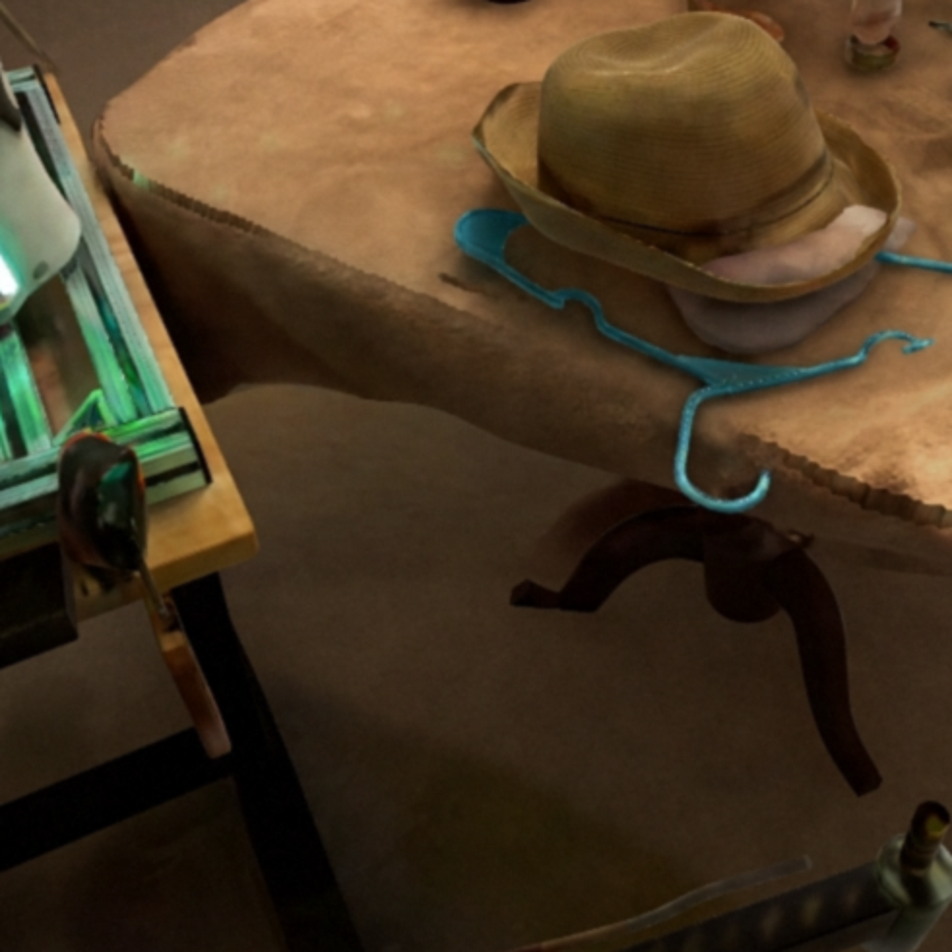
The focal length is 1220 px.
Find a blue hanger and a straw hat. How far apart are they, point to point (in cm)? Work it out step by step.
Blue hanger: at (724, 375), depth ≈ 78.4 cm
Straw hat: at (687, 185), depth ≈ 78.8 cm
Offset in the image plane ≈ 12.5 cm
Depth offset = 78.8 − 78.4 = 0.4 cm
Straight-line distance = √(offset in the image plane² + depth offset²) = √(12.5² + 0.4²) = 12.5 cm
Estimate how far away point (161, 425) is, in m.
0.762
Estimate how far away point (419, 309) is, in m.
0.853
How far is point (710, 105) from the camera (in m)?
0.763
